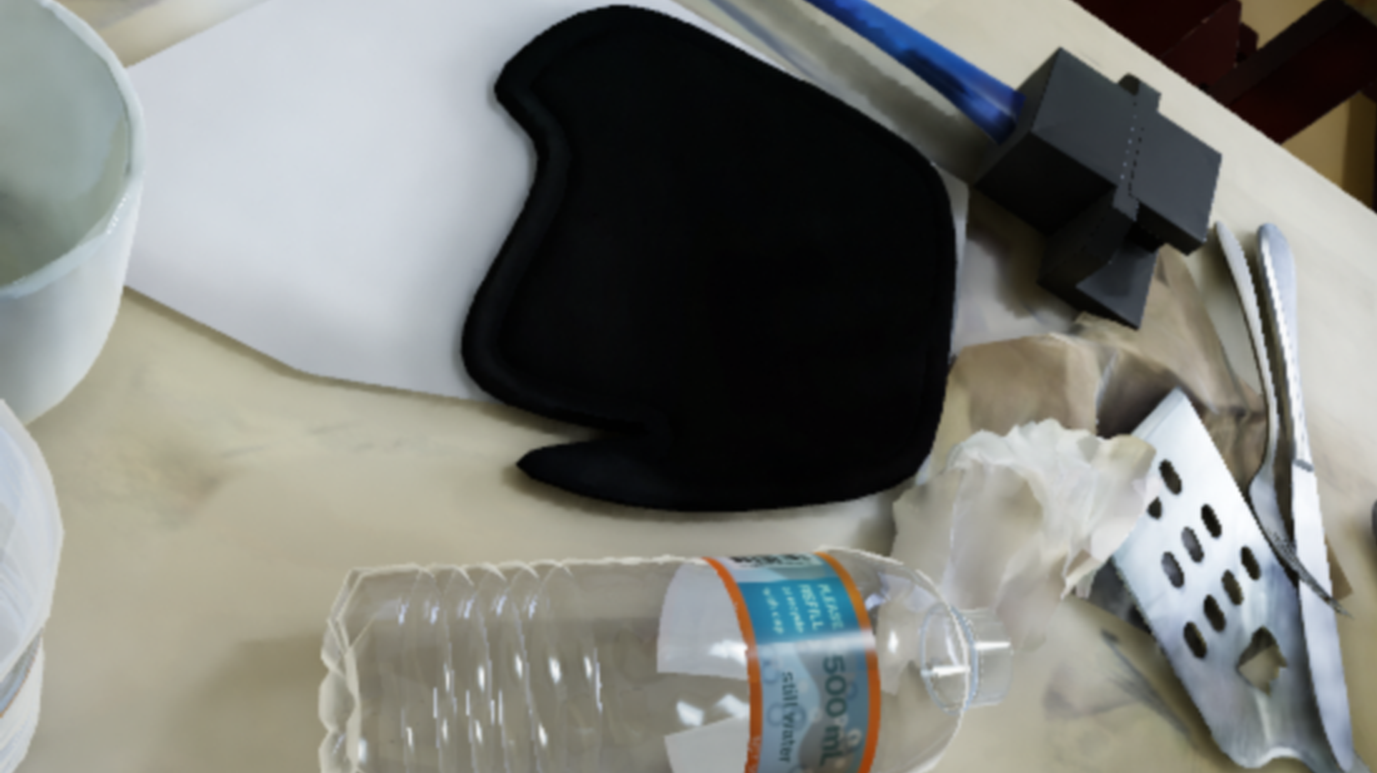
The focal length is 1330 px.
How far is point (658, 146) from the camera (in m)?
0.460
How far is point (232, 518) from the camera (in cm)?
35.3
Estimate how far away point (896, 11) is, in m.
0.560
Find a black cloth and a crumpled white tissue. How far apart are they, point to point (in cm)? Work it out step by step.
Black cloth: at (723, 179), depth: about 46.7 cm
Crumpled white tissue: at (1054, 528), depth: about 43.1 cm
Gap across the image: about 16.0 cm
Depth gap = 46.7 - 43.1 = 3.6 cm
Straight-line distance = sqrt(gap across the image^2 + depth gap^2) = sqrt(16.0^2 + 3.6^2) = 16.4 cm
